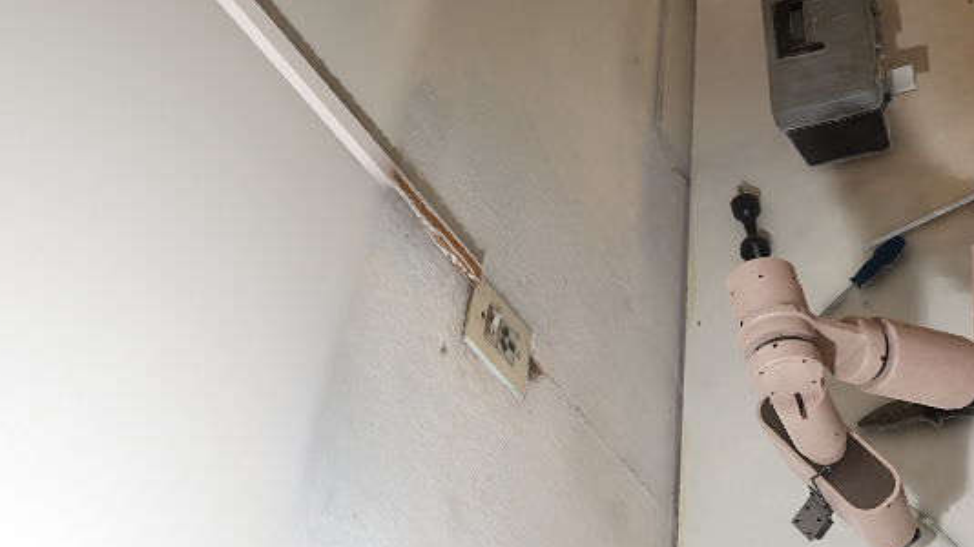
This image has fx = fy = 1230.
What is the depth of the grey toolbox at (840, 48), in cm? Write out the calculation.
Actual span: about 15.0 cm
Edge pixels: (766, 63), (882, 40)
Span in the image = sqrt((882 - 766)^2 + (63 - 40)^2) = 118 px
Depth = focal length * actual span / span in the image = 1230 * 15.0 / 118 = 156.4 cm
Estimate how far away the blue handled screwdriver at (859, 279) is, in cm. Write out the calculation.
Actual span: about 13.1 cm
Edge pixels: (826, 313), (902, 237)
Span in the image = sqrt((902 - 826)^2 + (313 - 237)^2) = 107 px
Depth = focal length * actual span / span in the image = 1230 * 13.1 / 107 = 150.6 cm
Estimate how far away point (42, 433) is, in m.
0.660
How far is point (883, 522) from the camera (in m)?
1.055
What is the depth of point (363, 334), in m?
0.951
